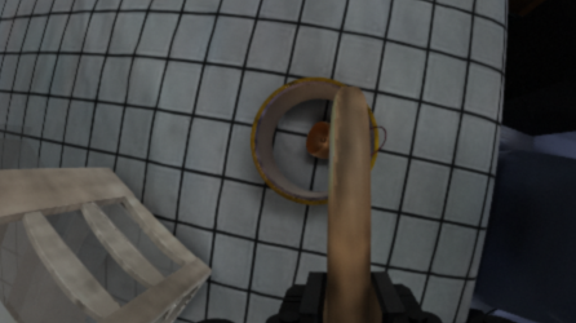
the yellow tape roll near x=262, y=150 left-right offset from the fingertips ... Left by 5.7 centimetres.
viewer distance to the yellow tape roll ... 25.3 centimetres.
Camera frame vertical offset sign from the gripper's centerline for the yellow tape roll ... Up.
